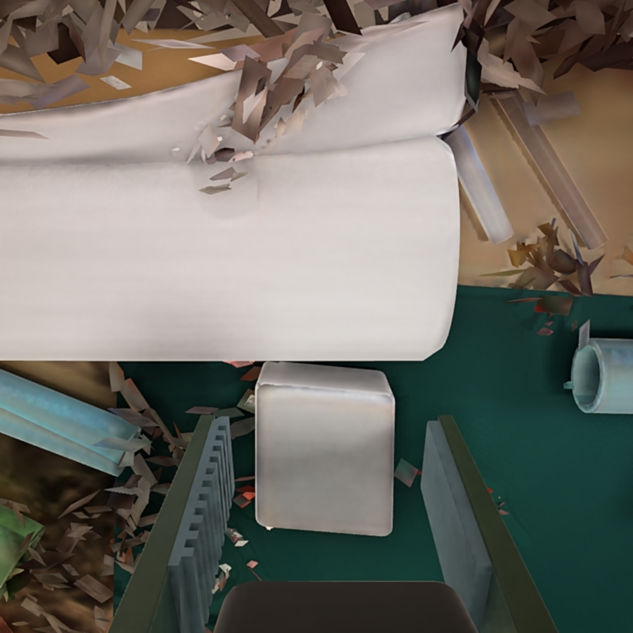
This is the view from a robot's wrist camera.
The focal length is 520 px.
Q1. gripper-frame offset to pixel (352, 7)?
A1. 0.7 centimetres to the right, then 10.9 centimetres up, then 4.3 centimetres forward

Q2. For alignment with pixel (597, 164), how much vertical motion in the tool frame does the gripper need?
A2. 7.0 centimetres up

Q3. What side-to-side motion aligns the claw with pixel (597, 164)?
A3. 7.8 centimetres to the right

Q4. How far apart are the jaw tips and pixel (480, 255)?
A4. 7.4 centimetres

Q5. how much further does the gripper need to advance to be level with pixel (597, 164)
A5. 4.3 centimetres

